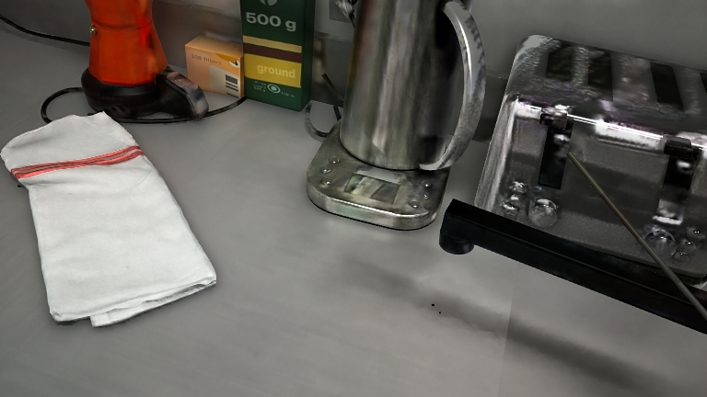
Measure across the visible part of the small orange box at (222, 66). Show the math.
True size ≈ 9.3 cm
Opposite edges: (186, 58), (243, 72)
Size in the image = √((243 - 186)² + (72 - 58)²) = 59 px
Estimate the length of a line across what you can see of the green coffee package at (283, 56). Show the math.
True size ≈ 10.1 cm
Opposite edges: (243, 56), (312, 56)
Size in the image = 312 - 243 = 69 px
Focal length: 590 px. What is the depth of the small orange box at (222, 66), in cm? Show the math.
Distance = focal length × true size / size in the image = 590 × 9.3 / 59 = 93.0 cm
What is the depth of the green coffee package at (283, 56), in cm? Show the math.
Distance = focal length × true size / size in the image = 590 × 10.1 / 69 = 86.4 cm
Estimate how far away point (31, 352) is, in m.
0.507
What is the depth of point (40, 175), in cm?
66.2
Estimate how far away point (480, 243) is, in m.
0.446
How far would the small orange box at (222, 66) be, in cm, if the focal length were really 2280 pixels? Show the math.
Distance = focal length × true size / size in the image = 2280 × 9.3 / 59 = 359.4 cm
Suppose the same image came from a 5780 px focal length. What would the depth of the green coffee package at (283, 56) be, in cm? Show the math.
Distance = focal length × true size / size in the image = 5780 × 10.1 / 69 = 846.1 cm
